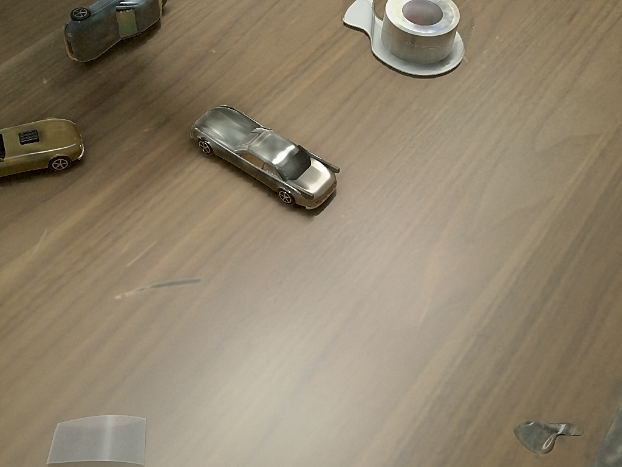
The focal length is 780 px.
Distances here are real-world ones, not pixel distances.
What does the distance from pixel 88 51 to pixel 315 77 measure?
124 millimetres

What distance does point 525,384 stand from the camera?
0.330 metres

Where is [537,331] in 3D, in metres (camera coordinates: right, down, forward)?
(0.101, 0.044, 0.346)

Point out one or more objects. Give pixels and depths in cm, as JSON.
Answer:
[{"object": "blue toy car", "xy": [116, 22], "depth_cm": 42.6}, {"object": "dark silver toy car", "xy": [216, 131], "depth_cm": 39.1}, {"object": "yellow toy car", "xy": [59, 138], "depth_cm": 38.0}]

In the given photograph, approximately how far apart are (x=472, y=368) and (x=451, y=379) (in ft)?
0.036

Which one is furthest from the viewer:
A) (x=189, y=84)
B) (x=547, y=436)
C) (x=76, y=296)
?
(x=189, y=84)

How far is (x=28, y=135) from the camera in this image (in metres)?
0.376

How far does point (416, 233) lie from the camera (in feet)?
1.227

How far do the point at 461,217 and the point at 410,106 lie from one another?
3.05 inches

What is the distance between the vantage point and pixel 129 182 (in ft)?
1.255

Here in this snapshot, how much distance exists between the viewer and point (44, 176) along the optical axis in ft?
1.252

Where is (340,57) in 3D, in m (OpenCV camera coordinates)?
(0.017, -0.101, 0.445)

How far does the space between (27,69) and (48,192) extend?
8.9cm

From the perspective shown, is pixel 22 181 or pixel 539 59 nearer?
pixel 22 181

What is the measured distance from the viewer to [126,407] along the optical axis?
1.031 ft

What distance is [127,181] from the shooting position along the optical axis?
0.383 m

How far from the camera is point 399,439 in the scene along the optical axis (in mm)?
313

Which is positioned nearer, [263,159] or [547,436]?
[547,436]
